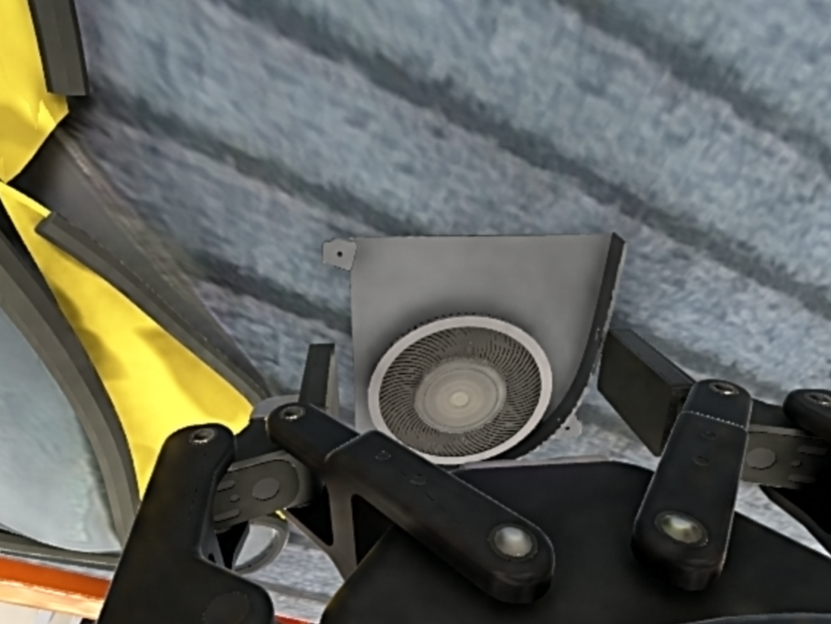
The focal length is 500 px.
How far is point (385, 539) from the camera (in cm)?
8.4
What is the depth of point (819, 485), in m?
0.114
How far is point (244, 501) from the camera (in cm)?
10.9
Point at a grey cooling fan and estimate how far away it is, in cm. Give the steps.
Position in the image: (483, 357)
Edge pixels: (352, 354), (601, 350)
Size in pixels = √((601 - 352)² + (354 - 350)²) = 249 px
Real size ≈ 8.2 cm
Distance = focal length · real size / size in pixels = 500 · 8.2 / 249 = 16.5 cm
